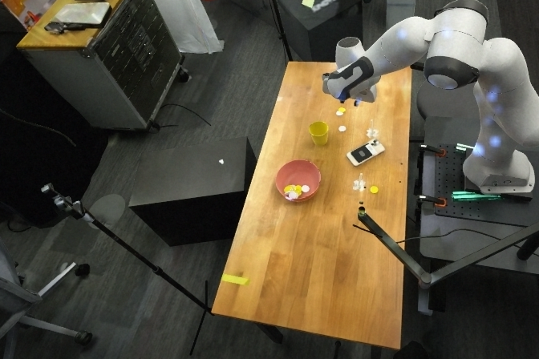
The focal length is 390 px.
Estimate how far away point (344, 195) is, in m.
1.460
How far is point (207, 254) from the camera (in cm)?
220.2
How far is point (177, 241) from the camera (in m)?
2.213
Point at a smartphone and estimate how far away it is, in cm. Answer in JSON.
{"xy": [378, 149], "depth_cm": 154.6}
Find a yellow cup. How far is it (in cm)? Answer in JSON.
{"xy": [319, 138], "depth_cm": 155.4}
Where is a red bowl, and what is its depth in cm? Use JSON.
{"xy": [305, 174], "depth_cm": 153.2}
